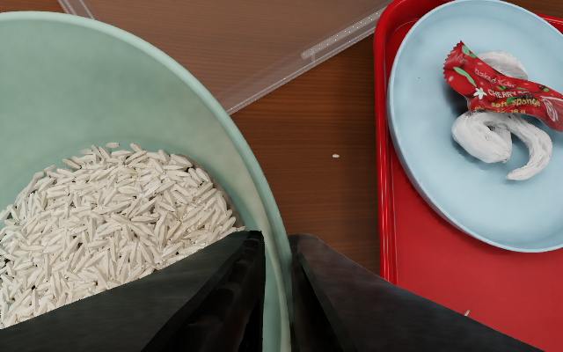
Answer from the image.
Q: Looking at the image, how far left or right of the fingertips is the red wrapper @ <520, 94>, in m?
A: Right 0.162 metres
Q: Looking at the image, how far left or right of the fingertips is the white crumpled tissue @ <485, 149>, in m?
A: Right 0.136 metres
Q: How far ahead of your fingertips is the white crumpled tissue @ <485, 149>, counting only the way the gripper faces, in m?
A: 0.186 metres
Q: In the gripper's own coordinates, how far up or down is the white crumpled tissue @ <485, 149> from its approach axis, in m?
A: Down 0.032 metres
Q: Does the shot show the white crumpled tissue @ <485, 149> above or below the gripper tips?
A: Above
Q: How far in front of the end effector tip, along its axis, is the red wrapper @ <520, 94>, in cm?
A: 20.2 centimetres
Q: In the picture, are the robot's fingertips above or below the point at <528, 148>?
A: Below
